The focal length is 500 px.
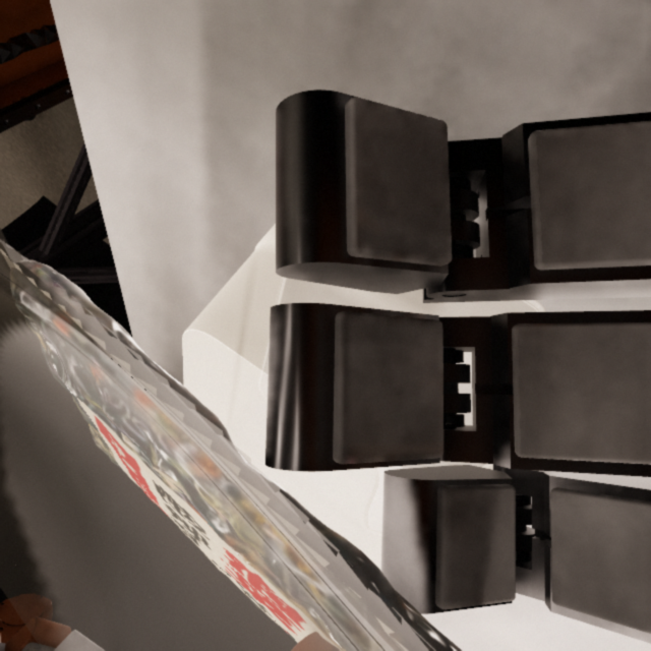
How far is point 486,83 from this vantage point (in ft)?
0.529

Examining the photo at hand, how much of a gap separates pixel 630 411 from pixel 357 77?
0.147 meters

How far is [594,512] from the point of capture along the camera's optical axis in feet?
0.369

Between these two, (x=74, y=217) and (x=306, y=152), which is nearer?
(x=306, y=152)

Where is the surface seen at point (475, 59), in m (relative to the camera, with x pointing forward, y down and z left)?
(0.158, -0.084, -0.047)

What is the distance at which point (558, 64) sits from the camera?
5.78 inches

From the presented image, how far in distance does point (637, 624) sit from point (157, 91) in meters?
0.271

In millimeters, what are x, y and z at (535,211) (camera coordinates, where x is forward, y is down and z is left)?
(92, -21, -38)

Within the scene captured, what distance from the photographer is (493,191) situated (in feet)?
0.331

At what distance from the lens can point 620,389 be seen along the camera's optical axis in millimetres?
93

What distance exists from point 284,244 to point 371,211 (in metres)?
0.015

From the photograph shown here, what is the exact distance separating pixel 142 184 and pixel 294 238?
10.37 inches

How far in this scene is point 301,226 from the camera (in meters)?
0.080

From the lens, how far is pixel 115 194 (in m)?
0.336

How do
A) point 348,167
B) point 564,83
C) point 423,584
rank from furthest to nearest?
point 564,83 → point 423,584 → point 348,167

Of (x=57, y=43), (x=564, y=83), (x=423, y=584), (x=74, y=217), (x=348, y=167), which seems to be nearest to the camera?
(x=348, y=167)

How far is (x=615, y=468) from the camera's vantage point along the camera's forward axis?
94 mm

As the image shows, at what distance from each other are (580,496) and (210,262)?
26.5 cm

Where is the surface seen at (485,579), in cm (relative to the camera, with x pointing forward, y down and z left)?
(11.4, 5.8, -3.6)

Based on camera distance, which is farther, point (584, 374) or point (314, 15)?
point (314, 15)

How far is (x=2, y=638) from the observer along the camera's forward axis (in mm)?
630

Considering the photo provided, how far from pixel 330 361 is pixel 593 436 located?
2.04 inches
